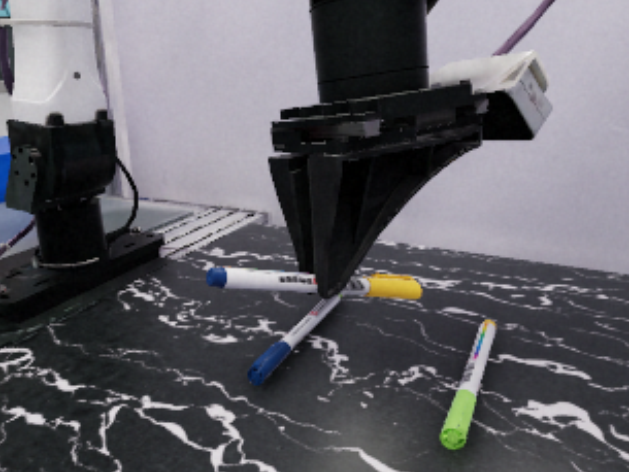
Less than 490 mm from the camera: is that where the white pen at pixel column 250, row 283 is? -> yes
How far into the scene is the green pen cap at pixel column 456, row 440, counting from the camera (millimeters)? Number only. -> 278
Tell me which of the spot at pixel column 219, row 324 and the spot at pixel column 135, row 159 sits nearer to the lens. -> spot at pixel column 219, row 324
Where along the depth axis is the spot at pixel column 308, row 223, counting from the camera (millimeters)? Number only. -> 279
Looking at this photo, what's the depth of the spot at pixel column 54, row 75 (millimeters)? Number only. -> 371
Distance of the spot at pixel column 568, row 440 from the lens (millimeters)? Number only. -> 293
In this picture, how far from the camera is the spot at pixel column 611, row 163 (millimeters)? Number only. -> 536
